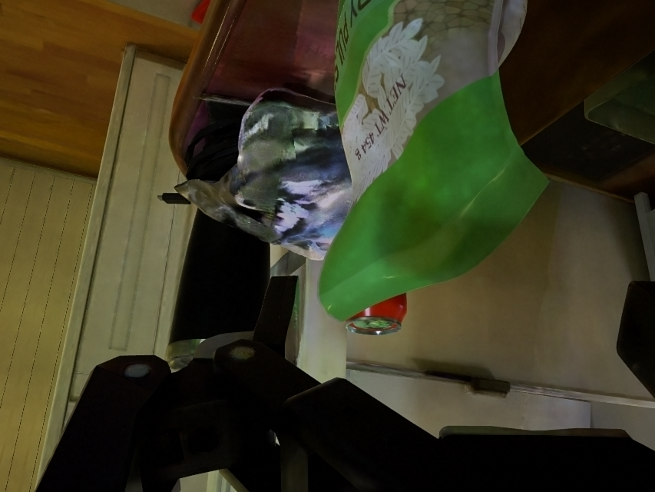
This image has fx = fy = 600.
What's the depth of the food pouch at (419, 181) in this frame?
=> 18.6 cm
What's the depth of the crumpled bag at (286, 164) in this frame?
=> 42.6 cm
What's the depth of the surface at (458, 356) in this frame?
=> 203.3 cm
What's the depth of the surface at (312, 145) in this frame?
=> 42.8 cm
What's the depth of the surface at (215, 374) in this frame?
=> 11.1 cm
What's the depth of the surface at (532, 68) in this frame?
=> 42.2 cm
